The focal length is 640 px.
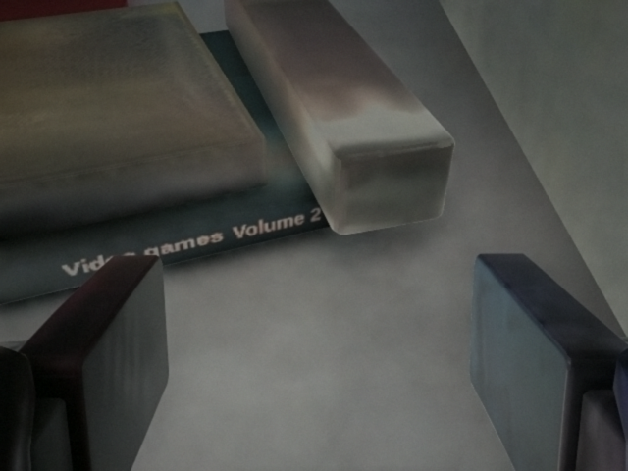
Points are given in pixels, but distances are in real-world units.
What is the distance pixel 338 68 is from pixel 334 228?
0.056 metres

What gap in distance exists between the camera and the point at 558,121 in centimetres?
21.0

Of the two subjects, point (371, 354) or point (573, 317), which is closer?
point (573, 317)

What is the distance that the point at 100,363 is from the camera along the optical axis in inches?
2.64

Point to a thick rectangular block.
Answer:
(135,148)

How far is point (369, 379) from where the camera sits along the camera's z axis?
0.521 ft

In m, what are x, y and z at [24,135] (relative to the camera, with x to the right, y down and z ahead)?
(-0.084, -0.029, 0.184)

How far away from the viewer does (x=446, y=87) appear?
28.2 centimetres

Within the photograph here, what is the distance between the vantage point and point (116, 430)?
0.238 ft

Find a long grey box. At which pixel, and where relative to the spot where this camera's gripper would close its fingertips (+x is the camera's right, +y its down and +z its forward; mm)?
[353,178], offset (9, -27, 64)

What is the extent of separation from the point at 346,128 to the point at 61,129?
0.277 ft

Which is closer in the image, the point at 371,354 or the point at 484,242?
the point at 371,354

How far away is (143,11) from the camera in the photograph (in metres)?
0.261

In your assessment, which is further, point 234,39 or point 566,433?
point 234,39

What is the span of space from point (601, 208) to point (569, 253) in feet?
0.063

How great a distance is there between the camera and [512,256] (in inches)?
3.65

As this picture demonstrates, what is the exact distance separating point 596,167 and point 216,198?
0.112 m

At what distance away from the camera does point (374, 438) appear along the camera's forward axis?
0.146 m

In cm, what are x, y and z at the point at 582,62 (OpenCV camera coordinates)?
(8.1, -5.2, 19.3)
